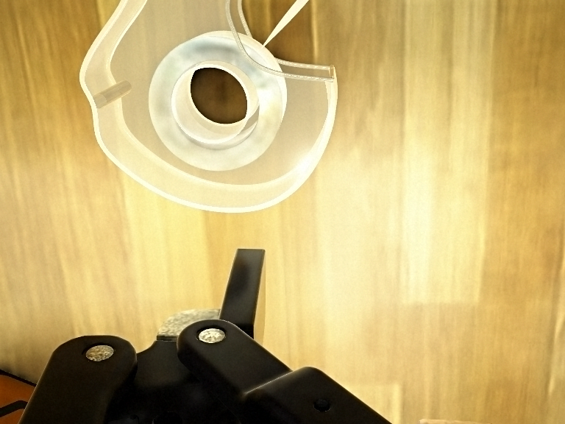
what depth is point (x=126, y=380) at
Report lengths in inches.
4.0 in, roughly.
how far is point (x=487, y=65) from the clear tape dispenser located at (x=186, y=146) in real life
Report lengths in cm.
Estimated: 9.5 cm.
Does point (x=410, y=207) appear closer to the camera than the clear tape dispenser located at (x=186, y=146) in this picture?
no
